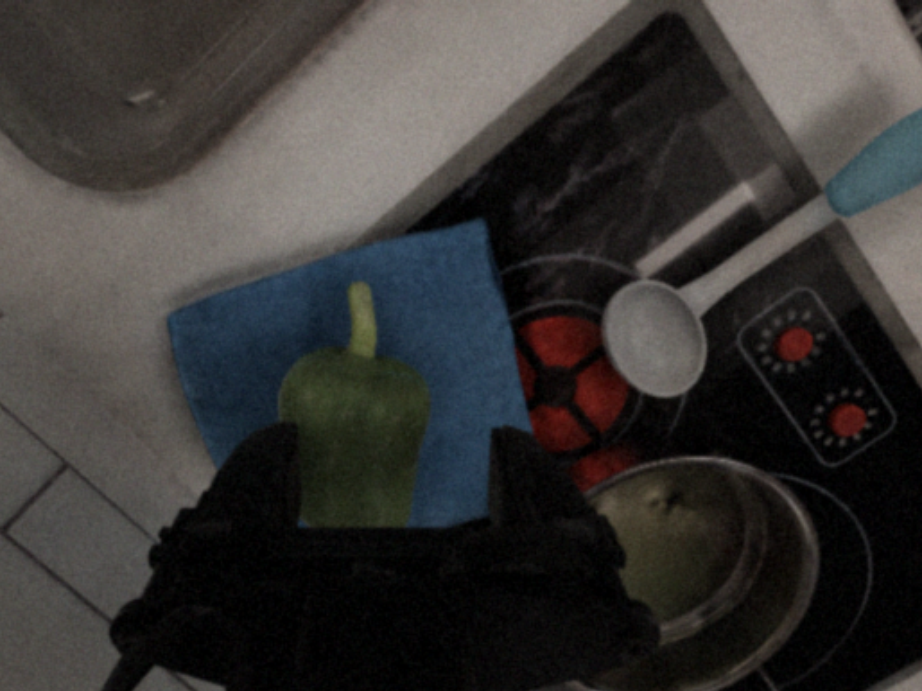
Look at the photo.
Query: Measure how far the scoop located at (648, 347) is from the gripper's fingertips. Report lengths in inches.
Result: Approximately 4.0 inches
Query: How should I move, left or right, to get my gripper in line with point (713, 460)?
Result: Right
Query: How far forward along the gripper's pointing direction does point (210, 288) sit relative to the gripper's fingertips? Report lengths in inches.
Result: Approximately 2.3 inches
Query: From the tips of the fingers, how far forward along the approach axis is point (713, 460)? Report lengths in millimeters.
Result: Approximately 22 millimeters
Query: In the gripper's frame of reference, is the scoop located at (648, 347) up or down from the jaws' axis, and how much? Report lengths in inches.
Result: Up by 0.5 inches
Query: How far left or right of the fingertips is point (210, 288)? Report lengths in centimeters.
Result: Left by 6.1 centimeters
